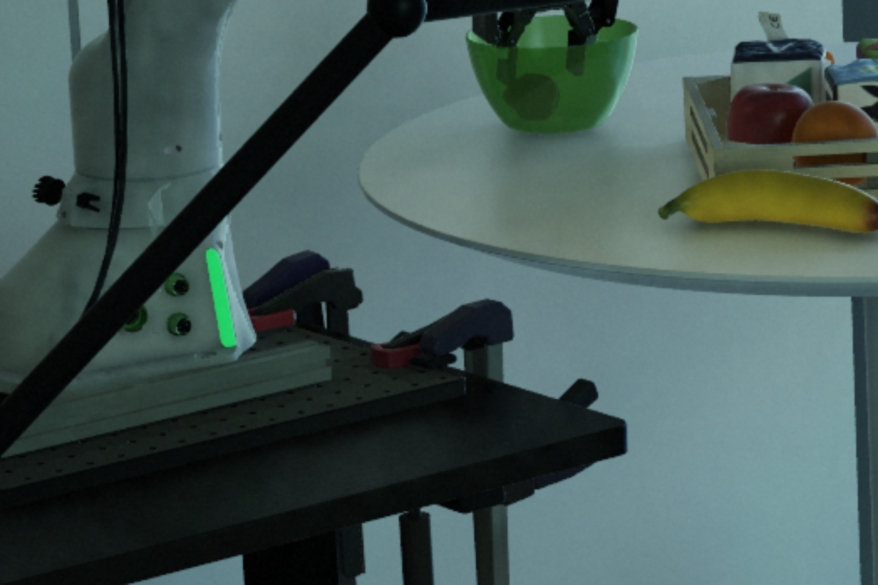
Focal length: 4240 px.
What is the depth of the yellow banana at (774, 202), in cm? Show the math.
Actual size: about 4.0 cm
Edge pixels: (773, 221), (777, 171)
Size in pixels = sqrt((777 - 773)^2 + (221 - 171)^2) = 50 px
Distance = focal length * actual size / size in pixels = 4240 * 4.0 / 50 = 339.2 cm
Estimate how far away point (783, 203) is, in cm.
333.3
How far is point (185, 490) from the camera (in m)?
2.94
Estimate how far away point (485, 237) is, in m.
3.35
